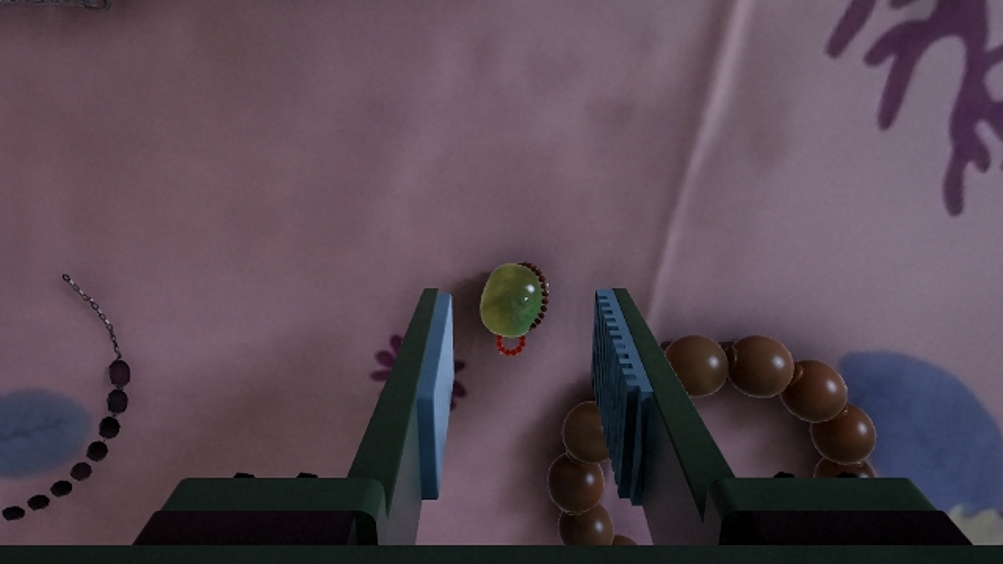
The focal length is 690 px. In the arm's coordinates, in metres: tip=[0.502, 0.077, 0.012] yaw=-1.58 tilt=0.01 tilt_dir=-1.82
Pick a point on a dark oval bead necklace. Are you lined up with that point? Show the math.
Dark oval bead necklace: at (108, 433)
Where the gripper would land: (523, 326)
Gap right in the picture: about -0.115 m
Gap up in the picture: about -0.038 m
Picture right, in the arm's axes = (cos(yaw), sin(yaw)) = (cos(-1.58), sin(-1.58)) = (-0.009, -1.000)
Picture up, in the arm's axes = (-sin(yaw), cos(yaw)) = (1.000, -0.009)
Move = gap right * picture right + gap up * picture up = -0.115 * (-0.009, -1.000) + (-0.038) * (1.000, -0.009) = (-0.037, 0.115) m
New position = tip + move = (0.502, 0.077) + (-0.037, 0.115) = (0.465, 0.192) m
Distance to move = sqrt((-0.037)^2 + 0.115^2) = 0.121 m
Lined up (within 0.02 m)? 0.121 >= 0.02, so no
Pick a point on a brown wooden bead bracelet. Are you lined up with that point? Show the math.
Brown wooden bead bracelet: at (829, 414)
Where the gripper would land: (523, 326)
Gap right in the picture: about 0.079 m
Gap up in the picture: about -0.025 m
Picture right, in the arm's axes = (cos(yaw), sin(yaw)) = (cos(-1.58), sin(-1.58)) = (-0.009, -1.000)
Picture up, in the arm's axes = (-sin(yaw), cos(yaw)) = (1.000, -0.009)
Move = gap right * picture right + gap up * picture up = 0.079 * (-0.009, -1.000) + (-0.025) * (1.000, -0.009) = (-0.026, -0.079) m
New position = tip + move = (0.502, 0.077) + (-0.026, -0.079) = (0.476, -0.002) m
Distance to move = sqrt((-0.026)^2 + (-0.079)^2) = 0.083 m
Lined up (within 0.02 m)? 0.083 >= 0.02, so no
